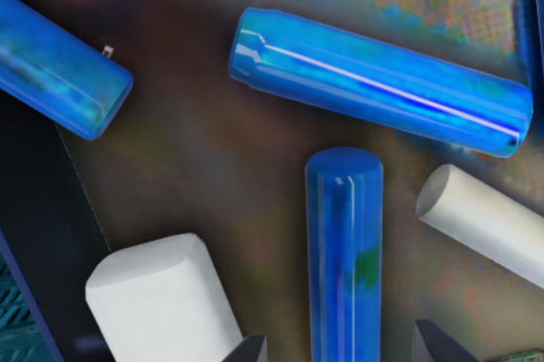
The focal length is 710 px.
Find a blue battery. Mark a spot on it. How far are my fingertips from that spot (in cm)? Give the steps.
Where the fingertips would meet: pixel (339, 358), depth ≈ 11.8 cm
Blue battery: pixel (340, 354), depth ≈ 14.1 cm
Ahead = object depth - fingertip depth = 14.1 - 11.8 = 2.3 cm
Right of the fingertips ≈ 0.0 cm
Down from the fingertips ≈ 0.5 cm
Distance = √(ahead² + right² + down²) = √(2.3² + 0.0² + 0.5²) = 2.4 cm
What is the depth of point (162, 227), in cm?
14.5
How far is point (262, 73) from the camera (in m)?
0.12
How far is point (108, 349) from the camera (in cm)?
16.0
